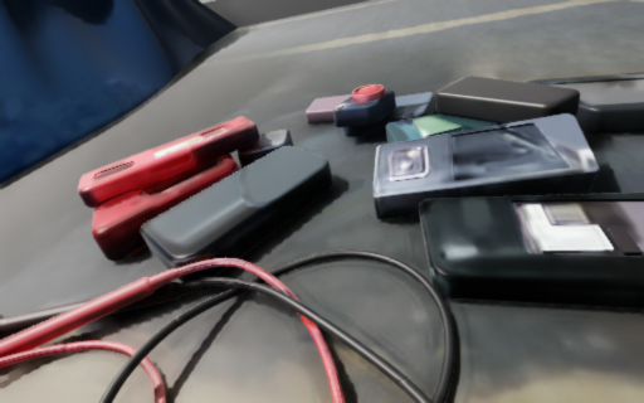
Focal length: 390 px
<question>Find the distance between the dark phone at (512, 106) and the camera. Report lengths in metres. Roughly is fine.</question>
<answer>0.22 m</answer>
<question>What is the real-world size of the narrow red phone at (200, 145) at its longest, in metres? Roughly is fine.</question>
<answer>0.12 m</answer>
